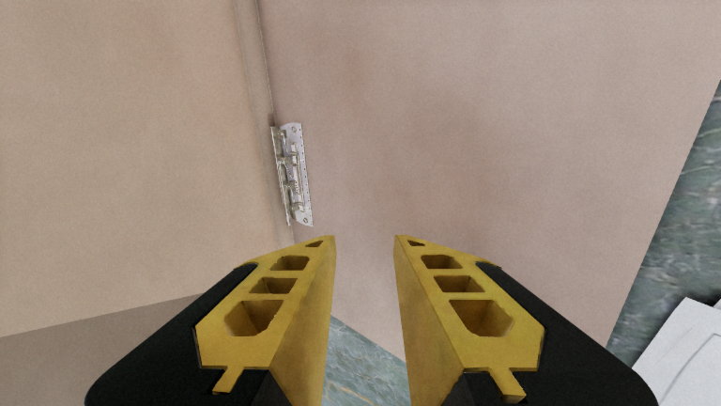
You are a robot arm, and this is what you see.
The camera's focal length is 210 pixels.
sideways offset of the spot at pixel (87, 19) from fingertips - 10.3 cm left
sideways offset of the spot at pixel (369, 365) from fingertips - 0.6 cm right
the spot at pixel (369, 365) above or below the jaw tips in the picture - below
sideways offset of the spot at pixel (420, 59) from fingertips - 2.9 cm right
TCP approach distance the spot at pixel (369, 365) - 2.1 cm
